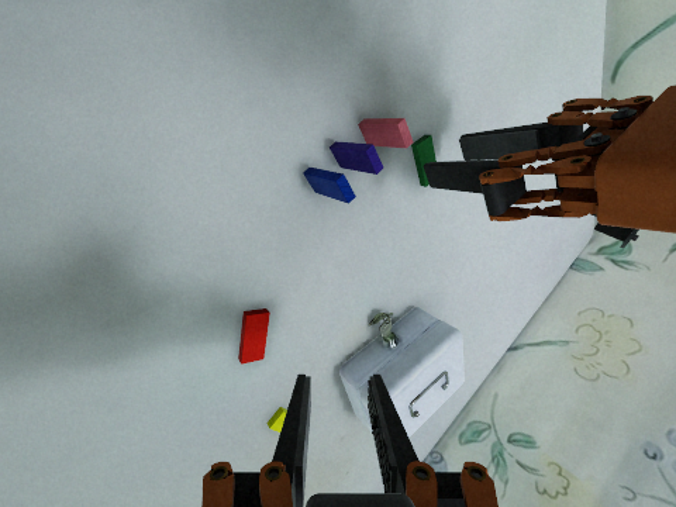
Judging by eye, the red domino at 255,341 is 239mm from the camera.
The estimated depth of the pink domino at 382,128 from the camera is 221mm.
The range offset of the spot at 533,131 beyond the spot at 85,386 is 36mm.
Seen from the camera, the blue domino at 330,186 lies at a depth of 205mm.
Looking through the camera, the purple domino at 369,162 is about 205mm away.
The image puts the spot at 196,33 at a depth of 162mm.
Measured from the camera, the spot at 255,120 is 194mm away.
